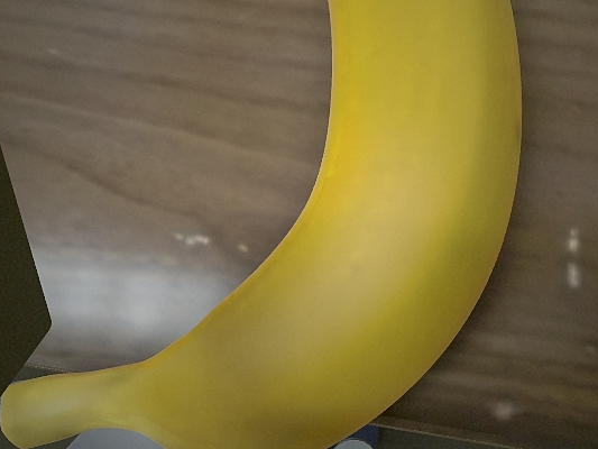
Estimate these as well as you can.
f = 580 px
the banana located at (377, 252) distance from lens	9.6 cm
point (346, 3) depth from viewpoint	10.6 cm
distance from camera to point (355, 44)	10.3 cm
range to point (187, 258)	13.4 cm
